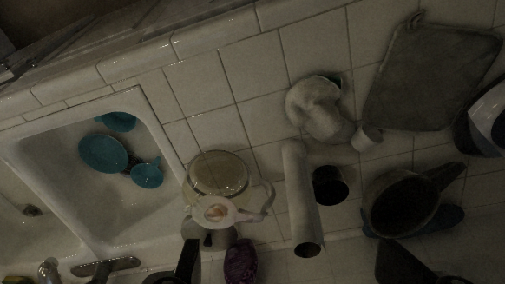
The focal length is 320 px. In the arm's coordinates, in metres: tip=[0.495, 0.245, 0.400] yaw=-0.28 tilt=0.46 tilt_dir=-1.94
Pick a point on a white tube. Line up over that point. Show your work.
White tube: at (306, 233)
Spot straight below the gripper: (259, 13)
Gap right in the picture ≈ 0.079 m
Gap up in the picture ≈ -0.248 m
Picture right, in the arm's axes = (cos(yaw), sin(yaw)) = (cos(-0.28), sin(-0.28)) = (0.961, -0.276)
Picture up, in the arm's axes = (-sin(yaw), cos(yaw)) = (0.276, 0.961)
Move = gap right × picture right + gap up × picture up = 0.079 × (0.961, -0.276) + (-0.248) × (0.276, 0.961) = (0.007, -0.260) m
New position = tip + move = (0.495, 0.245) + (0.007, -0.260) = (0.502, -0.015) m
Distance to move = √(0.007² + (-0.260)²) = 0.260 m
Already lined up (within 0.02 m)? 0.260 ≥ 0.02, so no
